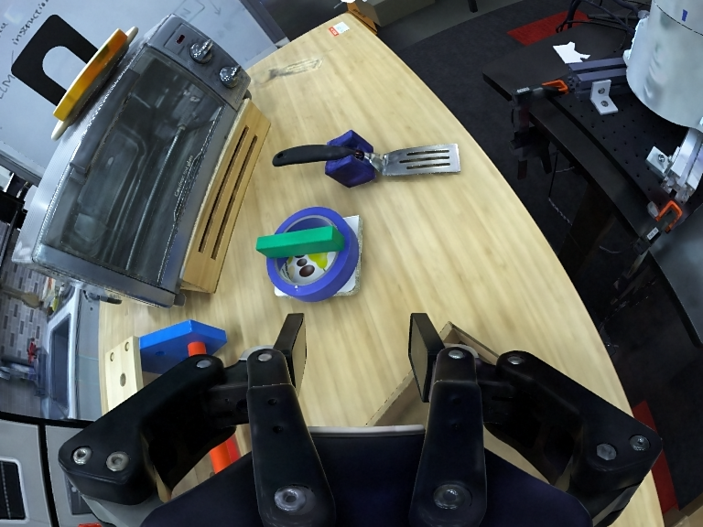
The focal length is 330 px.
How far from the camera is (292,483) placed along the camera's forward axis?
4.6 centimetres

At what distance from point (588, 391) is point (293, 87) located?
61.9cm

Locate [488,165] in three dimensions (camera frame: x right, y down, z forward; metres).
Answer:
(0.154, -0.111, 0.344)

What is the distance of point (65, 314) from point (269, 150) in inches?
26.47

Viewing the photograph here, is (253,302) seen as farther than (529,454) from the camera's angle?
Yes

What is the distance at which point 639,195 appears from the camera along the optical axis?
0.331m

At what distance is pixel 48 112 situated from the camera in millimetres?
750

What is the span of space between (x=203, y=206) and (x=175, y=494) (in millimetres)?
369

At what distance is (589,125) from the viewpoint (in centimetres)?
37.8

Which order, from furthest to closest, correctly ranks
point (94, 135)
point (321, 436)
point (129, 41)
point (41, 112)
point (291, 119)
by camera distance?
point (41, 112), point (291, 119), point (129, 41), point (94, 135), point (321, 436)

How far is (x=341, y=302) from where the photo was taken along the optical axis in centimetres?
35.6

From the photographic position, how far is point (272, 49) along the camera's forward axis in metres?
1.053

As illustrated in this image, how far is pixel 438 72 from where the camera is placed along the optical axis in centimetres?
153.5

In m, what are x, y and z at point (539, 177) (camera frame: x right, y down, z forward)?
(0.735, -0.334, 1.135)

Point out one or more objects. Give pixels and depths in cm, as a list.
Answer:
- green box [315, 236]: 31.6 cm
- wooden stand [196, 277]: 40.4 cm
- blue tape roll [315, 287]: 33.0 cm
- spatula [352, 167]: 36.5 cm
- black bookend [28, 73]: 28.6 cm
- silver toaster oven [158, 163]: 34.7 cm

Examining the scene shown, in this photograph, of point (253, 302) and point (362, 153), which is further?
point (253, 302)

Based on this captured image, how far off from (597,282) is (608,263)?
83mm

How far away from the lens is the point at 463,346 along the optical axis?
4.46 inches
